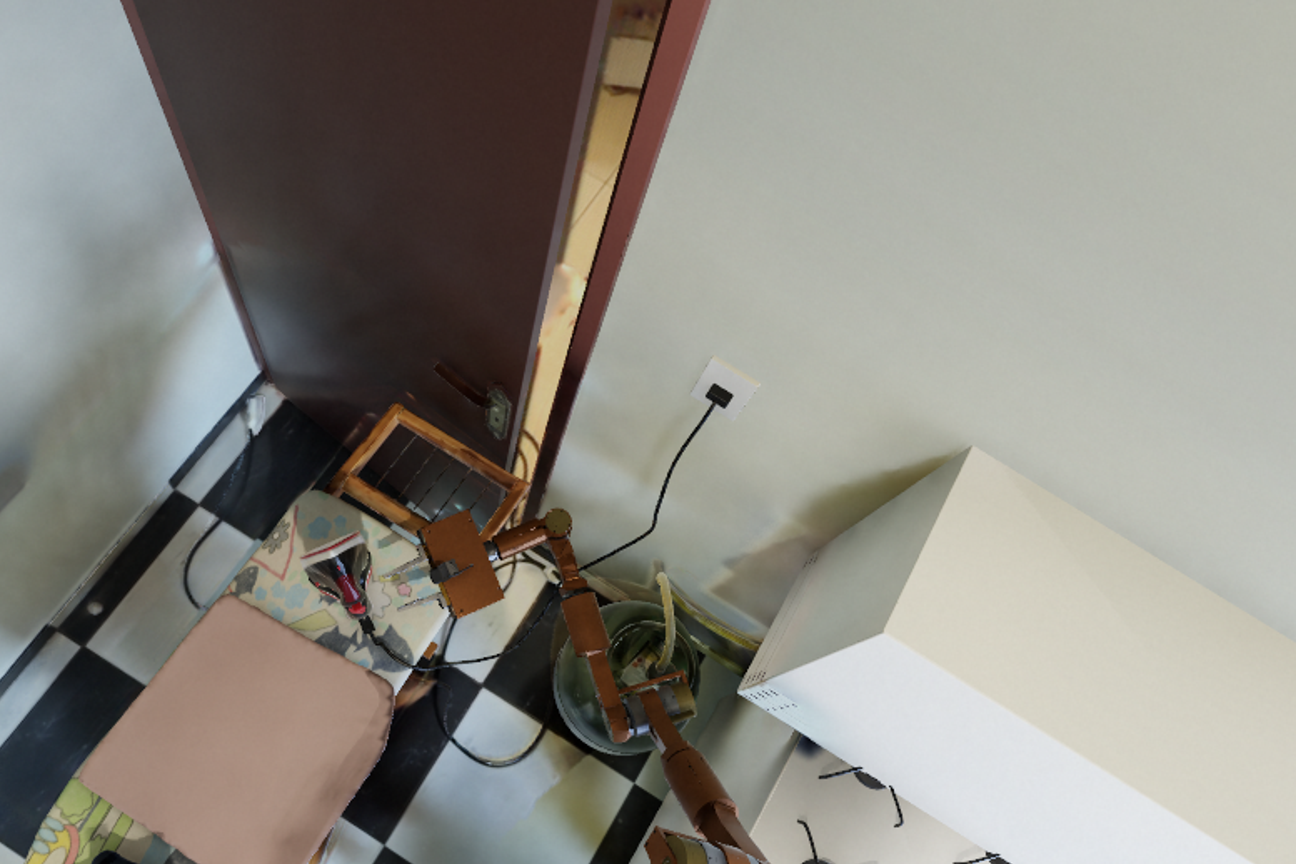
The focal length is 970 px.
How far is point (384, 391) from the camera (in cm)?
192.4
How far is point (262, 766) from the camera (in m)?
1.52
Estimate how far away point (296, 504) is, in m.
1.67
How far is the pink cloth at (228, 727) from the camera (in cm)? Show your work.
Physical size ≈ 37.4 cm
Edges: (153, 675), (345, 809)
Apparent size = √((345 - 153)² + (809 - 675)²) = 234 px
Depth = focal length · physical size / apparent size = 970 · 37.4 / 234 = 155.0 cm
